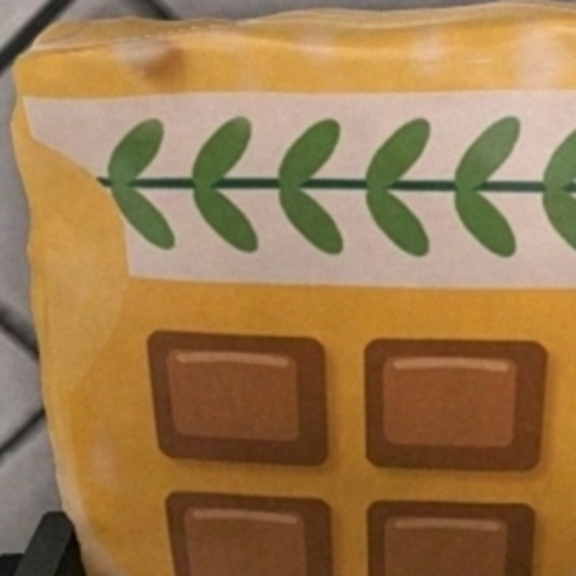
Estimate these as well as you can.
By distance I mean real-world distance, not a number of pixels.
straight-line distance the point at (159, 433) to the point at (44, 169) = 3.5cm
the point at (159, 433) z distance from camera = 11.5cm
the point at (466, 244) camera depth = 9.8cm
